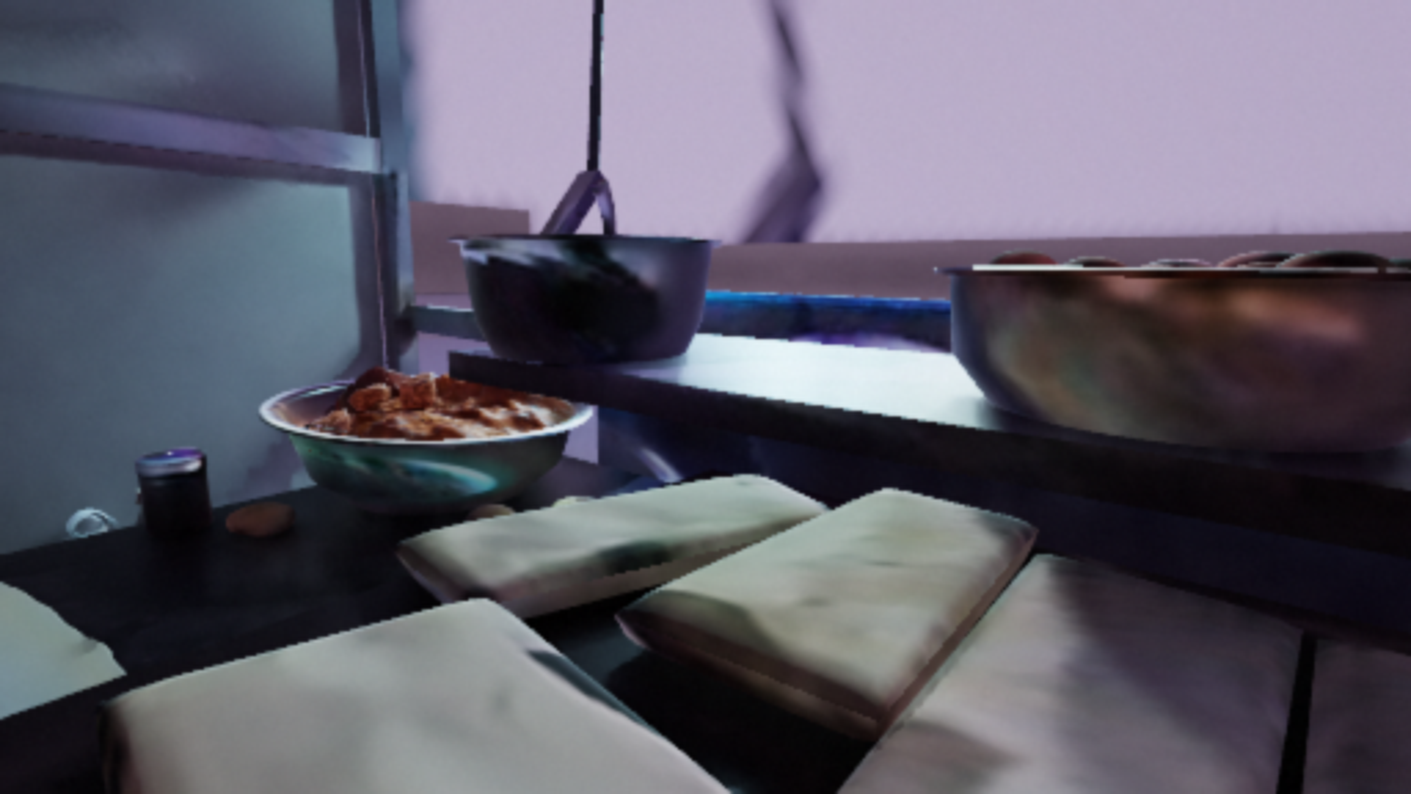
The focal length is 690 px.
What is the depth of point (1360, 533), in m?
0.256
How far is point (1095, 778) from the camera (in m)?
0.151
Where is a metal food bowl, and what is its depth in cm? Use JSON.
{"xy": [428, 481], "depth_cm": 70.7}
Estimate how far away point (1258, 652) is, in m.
0.203
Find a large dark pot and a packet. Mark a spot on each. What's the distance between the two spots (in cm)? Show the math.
Large dark pot: pixel (643, 293), depth ≈ 53.5 cm
Packet: pixel (886, 607), depth ≈ 21.0 cm
Gap across the image ≈ 17.7 cm
Depth gap = 53.5 - 21.0 = 32.5 cm
Straight-line distance = √(gap across the image² + depth gap²) = √(17.7² + 32.5²) = 37.0 cm
